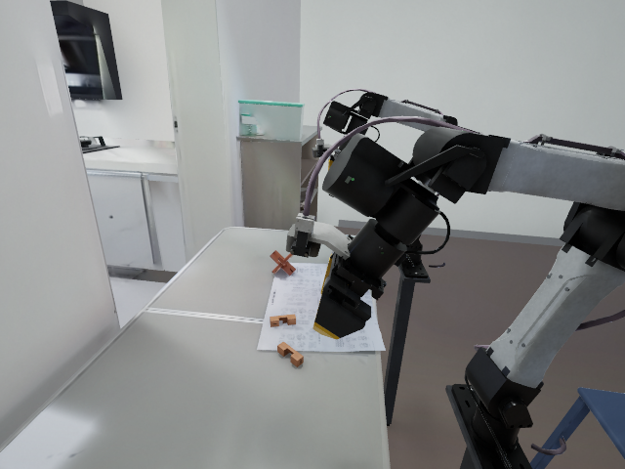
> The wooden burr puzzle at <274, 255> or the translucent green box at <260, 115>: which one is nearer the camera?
The wooden burr puzzle
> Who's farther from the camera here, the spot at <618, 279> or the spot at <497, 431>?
The spot at <497, 431>
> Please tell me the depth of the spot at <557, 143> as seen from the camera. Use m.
0.372 metres
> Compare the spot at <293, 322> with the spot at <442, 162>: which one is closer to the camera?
The spot at <442, 162>
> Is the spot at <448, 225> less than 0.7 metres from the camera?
Yes
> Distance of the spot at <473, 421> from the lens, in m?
0.559 metres
